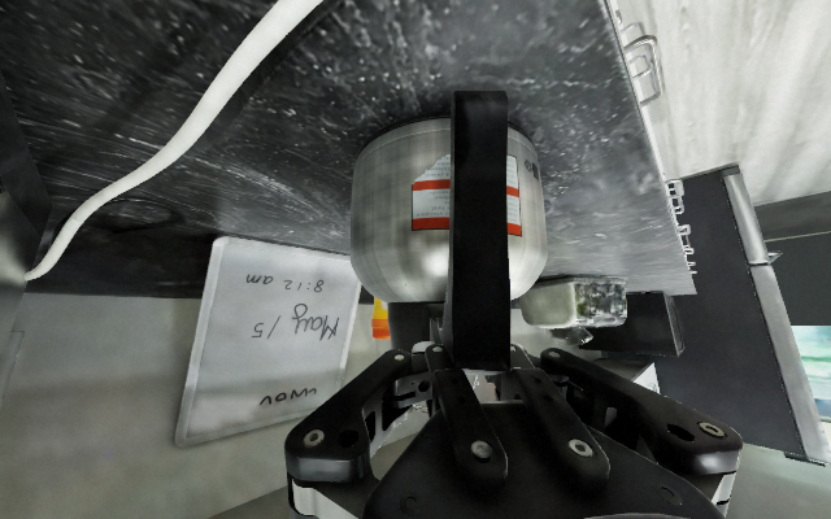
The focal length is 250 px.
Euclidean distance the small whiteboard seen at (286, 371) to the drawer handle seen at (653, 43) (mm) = 704
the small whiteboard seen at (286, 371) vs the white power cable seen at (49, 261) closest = white power cable
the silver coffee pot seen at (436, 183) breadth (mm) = 137
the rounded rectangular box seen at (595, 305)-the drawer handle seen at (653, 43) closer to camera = drawer handle
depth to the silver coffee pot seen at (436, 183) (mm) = 153
